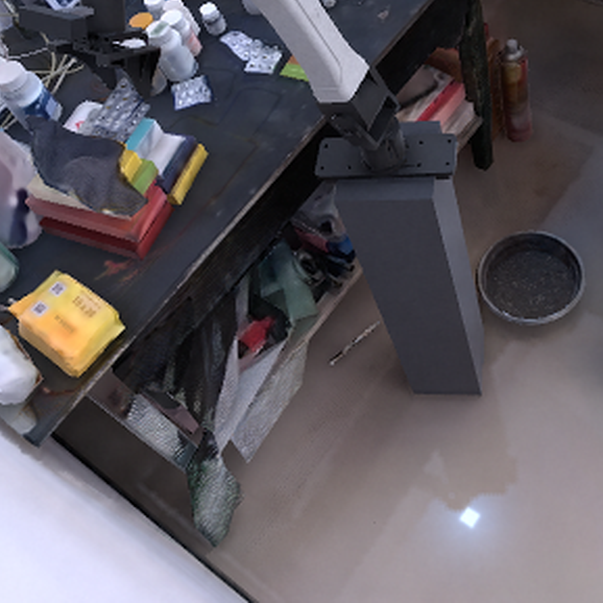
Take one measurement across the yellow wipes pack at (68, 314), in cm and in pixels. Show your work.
Real size ≈ 10.1 cm
Opposite edges: (37, 349), (91, 291)
Size in pixels = sqrt((91 - 37)^2 + (349 - 291)^2) = 79 px
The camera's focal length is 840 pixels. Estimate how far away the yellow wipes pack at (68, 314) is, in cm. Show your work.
Depth = focal length * real size / size in pixels = 840 * 10.1 / 79 = 107.4 cm
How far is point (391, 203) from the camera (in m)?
1.165
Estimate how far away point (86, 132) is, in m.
1.209
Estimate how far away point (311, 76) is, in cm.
105.7
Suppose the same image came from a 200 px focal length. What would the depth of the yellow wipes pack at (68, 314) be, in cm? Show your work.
Depth = focal length * real size / size in pixels = 200 * 10.1 / 79 = 25.6 cm
